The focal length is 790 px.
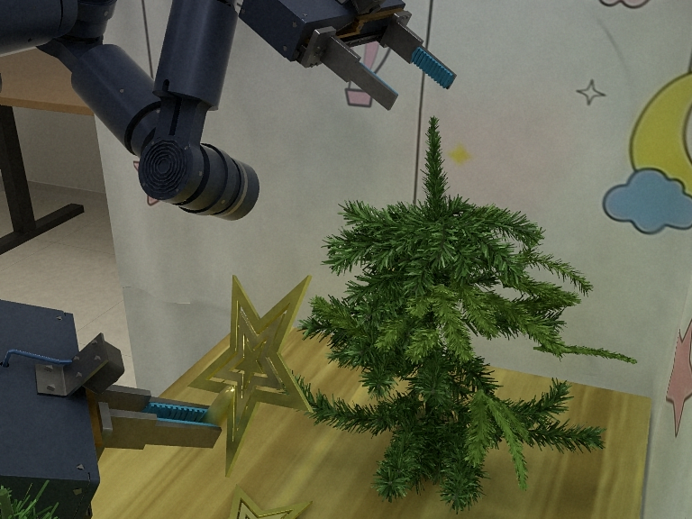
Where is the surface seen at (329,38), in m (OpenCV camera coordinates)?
(-0.015, -0.201, 0.721)

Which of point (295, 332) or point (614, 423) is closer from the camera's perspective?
point (614, 423)

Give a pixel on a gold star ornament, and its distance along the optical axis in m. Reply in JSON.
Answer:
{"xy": [233, 407], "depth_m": 0.541}

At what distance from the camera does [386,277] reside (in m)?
0.783

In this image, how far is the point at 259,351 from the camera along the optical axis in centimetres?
53.7

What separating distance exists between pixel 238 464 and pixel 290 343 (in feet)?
0.883

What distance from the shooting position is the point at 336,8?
74.5 cm

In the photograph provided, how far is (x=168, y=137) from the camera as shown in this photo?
33.66 inches

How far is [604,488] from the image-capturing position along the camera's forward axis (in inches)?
34.36

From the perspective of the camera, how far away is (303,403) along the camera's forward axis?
48.9cm

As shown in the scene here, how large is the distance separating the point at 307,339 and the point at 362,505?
1.163 ft

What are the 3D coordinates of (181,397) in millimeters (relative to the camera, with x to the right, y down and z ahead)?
(-216, 182, 1041)

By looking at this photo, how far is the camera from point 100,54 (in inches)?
37.88

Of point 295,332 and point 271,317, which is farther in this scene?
point 295,332

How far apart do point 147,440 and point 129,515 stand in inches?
14.59

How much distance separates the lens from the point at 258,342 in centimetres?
54.1

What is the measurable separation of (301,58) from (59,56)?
43.2 centimetres

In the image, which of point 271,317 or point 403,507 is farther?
point 403,507
